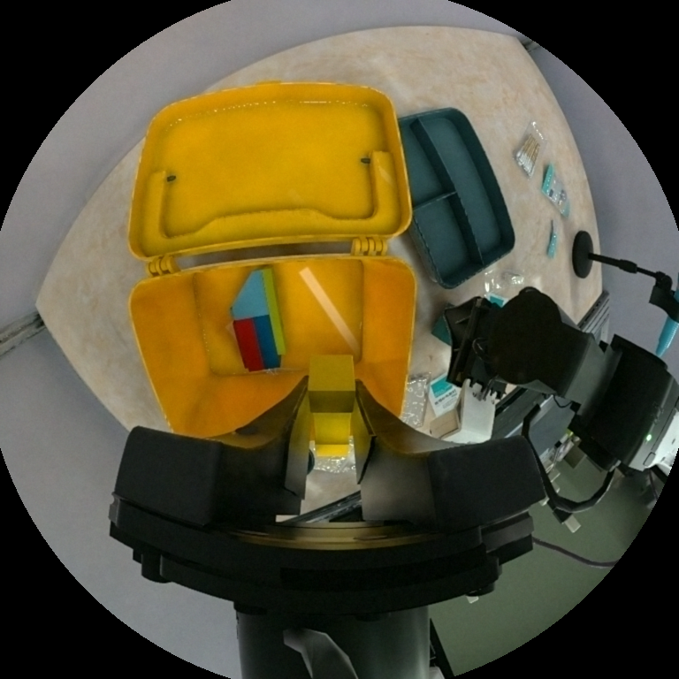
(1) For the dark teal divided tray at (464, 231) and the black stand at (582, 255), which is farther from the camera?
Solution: The black stand.
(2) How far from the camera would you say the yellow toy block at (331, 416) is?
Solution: About 14.5 centimetres.
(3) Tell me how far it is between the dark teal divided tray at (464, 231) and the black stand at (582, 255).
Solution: About 35.7 centimetres.
